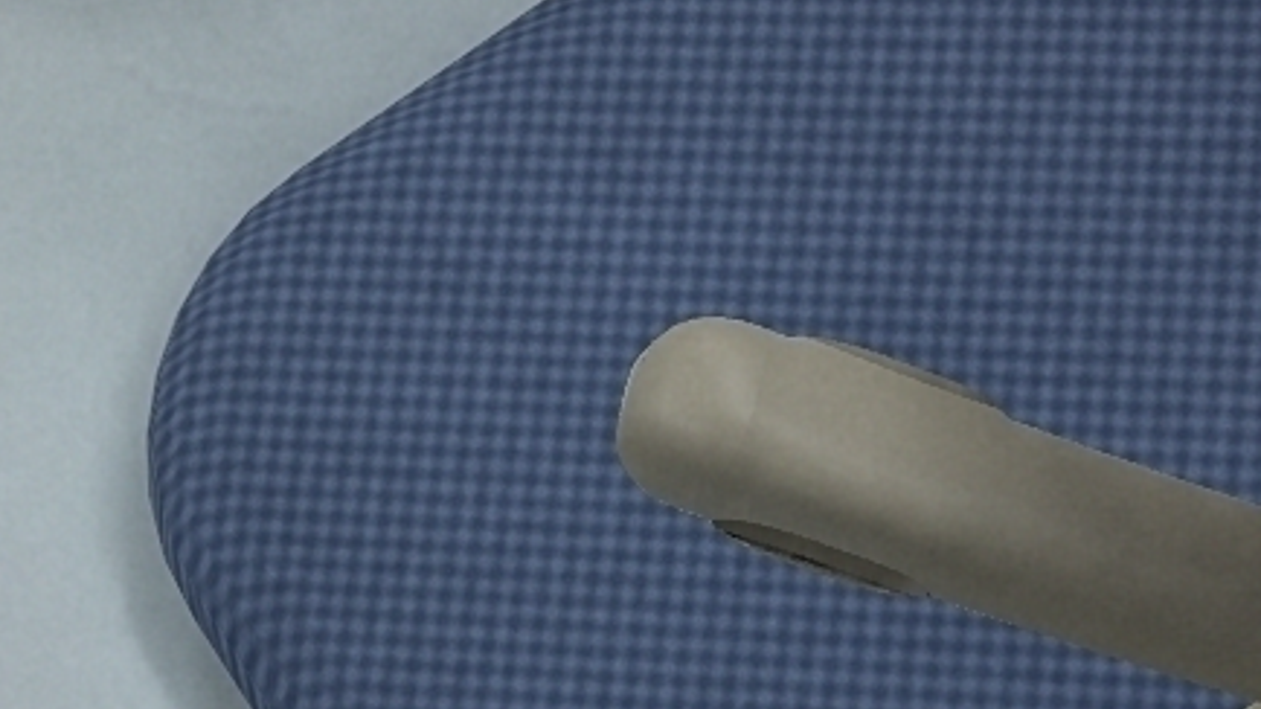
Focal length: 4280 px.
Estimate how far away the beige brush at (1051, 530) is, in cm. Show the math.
Physical span ≈ 2.5 cm
Endpoints: (1019, 625), (1080, 445)
Span in pixels = √((1080 - 1019)² + (625 - 445)²) = 190 px
Distance = focal length · physical span / span in pixels = 4280 · 2.5 / 190 = 56.3 cm
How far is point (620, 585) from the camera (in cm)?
90.5
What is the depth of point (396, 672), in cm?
91.2
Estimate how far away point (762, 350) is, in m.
0.534
